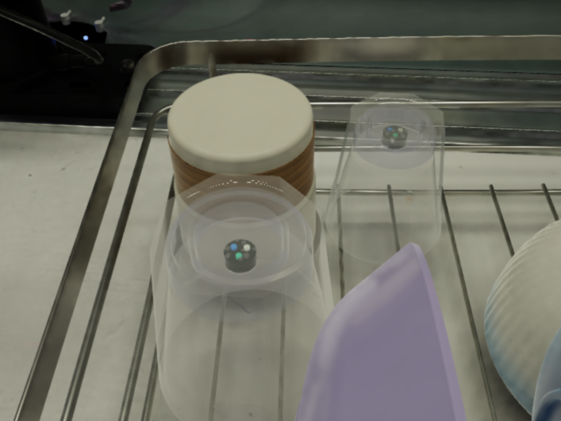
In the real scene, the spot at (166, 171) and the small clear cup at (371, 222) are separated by 16.7 centimeters, point to point.
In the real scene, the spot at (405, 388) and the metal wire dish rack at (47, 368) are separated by 14.3 centimeters, point to point.
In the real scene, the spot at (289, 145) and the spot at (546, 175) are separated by 21.7 centimeters, point to point.
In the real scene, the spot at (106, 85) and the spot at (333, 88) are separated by 16.6 centimeters, point to point.
